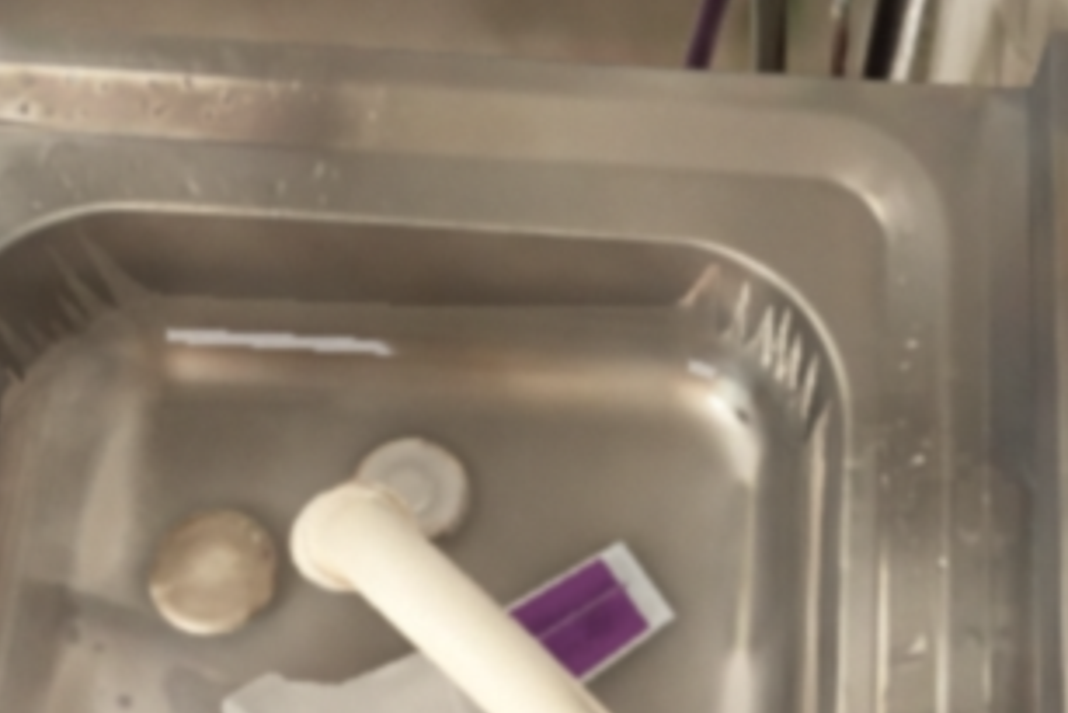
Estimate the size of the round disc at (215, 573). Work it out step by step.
True span: about 5.8 cm
Edges: (149, 573), (278, 573)
Span in pixels = 278 - 149 = 129 px
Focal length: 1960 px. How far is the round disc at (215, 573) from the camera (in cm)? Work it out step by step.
Depth = focal length * true span / span in pixels = 1960 * 5.8 / 129 = 88.1 cm
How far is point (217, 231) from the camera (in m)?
0.863
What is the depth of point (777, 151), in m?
0.876
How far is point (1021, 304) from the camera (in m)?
0.850
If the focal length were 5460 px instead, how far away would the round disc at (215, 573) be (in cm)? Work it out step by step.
Depth = focal length * true span / span in pixels = 5460 * 5.8 / 129 = 245.5 cm
